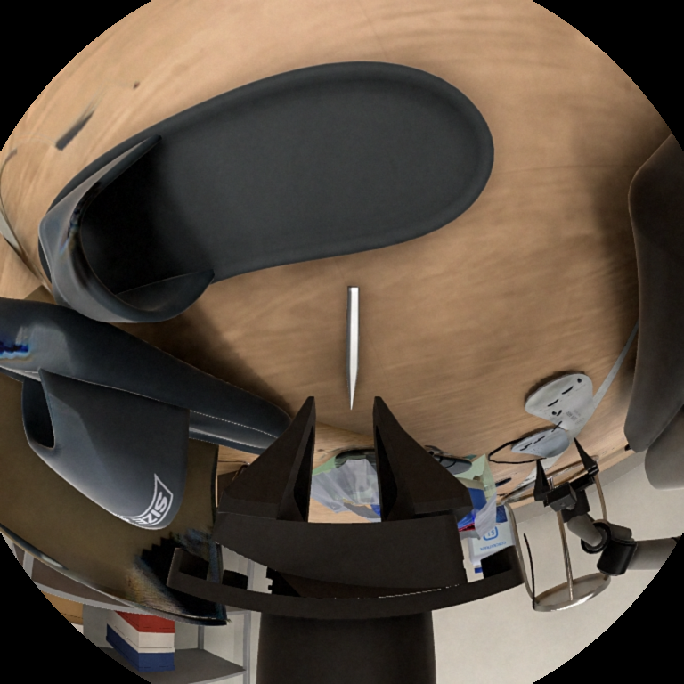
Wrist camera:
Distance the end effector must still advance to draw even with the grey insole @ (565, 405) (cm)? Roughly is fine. 6 cm
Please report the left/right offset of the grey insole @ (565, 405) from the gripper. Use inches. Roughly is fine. right by 11 in
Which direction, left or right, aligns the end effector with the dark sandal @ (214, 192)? left
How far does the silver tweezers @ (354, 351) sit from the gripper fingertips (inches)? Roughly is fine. 2 in
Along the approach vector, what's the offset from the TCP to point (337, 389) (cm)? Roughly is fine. 6 cm
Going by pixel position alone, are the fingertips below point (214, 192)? yes
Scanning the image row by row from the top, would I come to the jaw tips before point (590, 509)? yes
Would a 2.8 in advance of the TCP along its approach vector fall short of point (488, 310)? no
